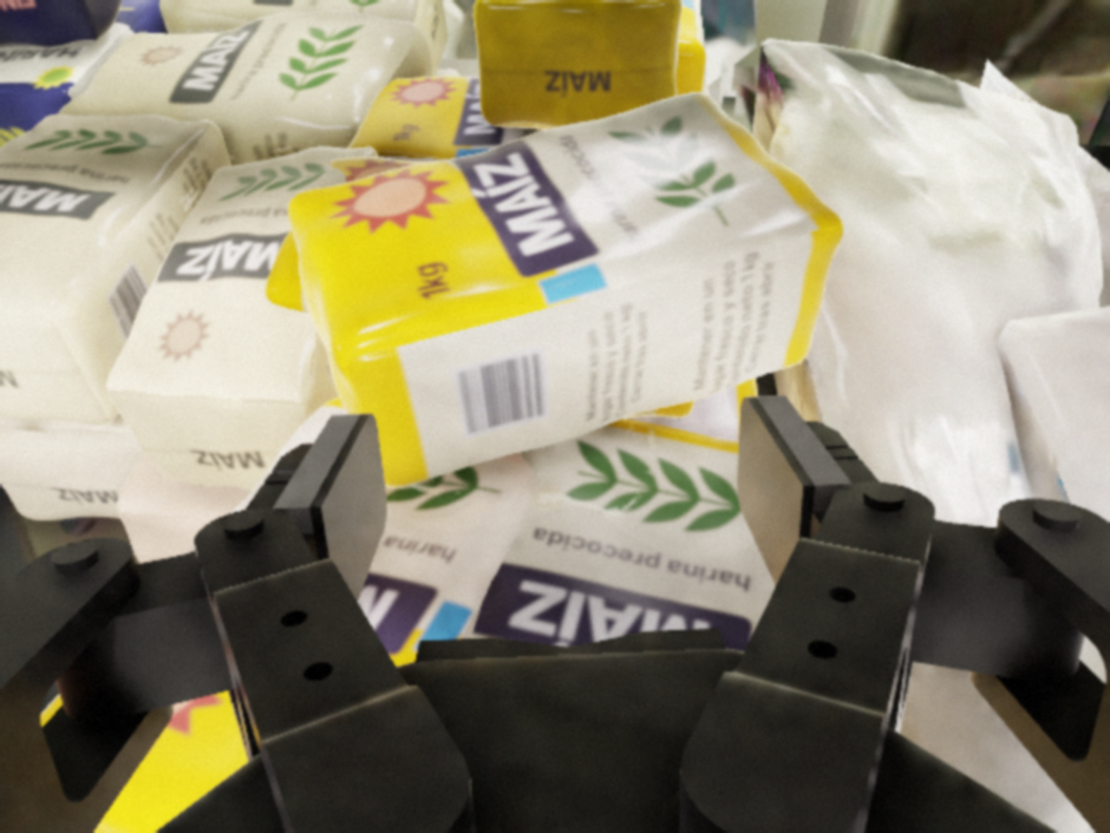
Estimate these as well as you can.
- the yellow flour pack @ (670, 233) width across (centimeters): 10.4
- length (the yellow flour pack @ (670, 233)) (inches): 6.3
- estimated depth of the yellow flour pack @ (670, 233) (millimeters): 265
